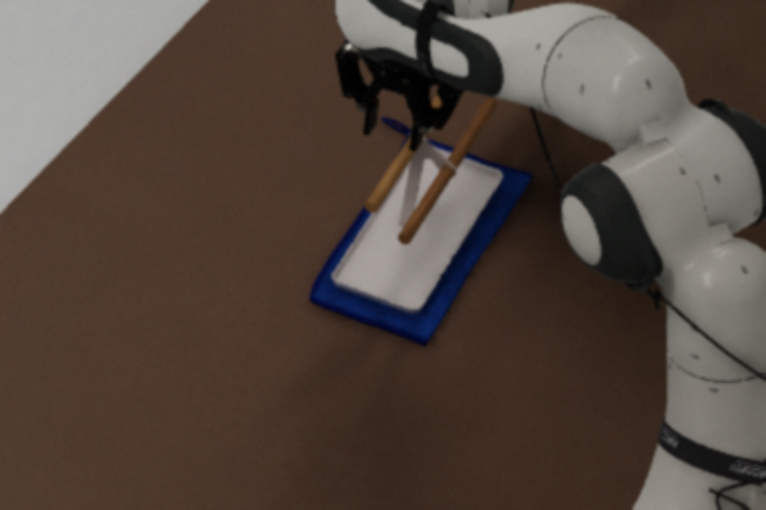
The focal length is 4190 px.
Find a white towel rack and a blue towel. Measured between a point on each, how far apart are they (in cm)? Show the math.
White towel rack: at (409, 205), depth ≈ 455.0 cm
Blue towel: at (514, 183), depth ≈ 463.1 cm
Gap across the image ≈ 12.6 cm
Depth gap = 463.1 - 455.0 = 8.1 cm
Straight-line distance = √(gap across the image² + depth gap²) = √(12.6² + 8.1²) = 15.0 cm
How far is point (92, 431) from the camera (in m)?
4.36
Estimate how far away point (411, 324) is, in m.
4.47
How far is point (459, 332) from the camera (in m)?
4.47
